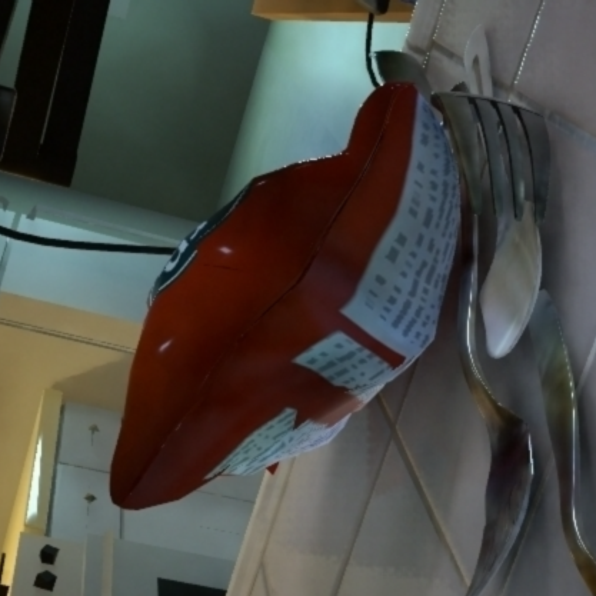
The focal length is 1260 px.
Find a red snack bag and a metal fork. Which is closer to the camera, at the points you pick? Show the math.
Red snack bag: at (220, 373), depth ≈ 34.2 cm
Metal fork: at (519, 472), depth ≈ 29.1 cm
Compare the depths: 29.1 < 34.2
Closer to the camera: metal fork
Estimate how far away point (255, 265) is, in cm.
35.7
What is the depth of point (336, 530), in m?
0.435
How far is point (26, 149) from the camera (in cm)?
86.1
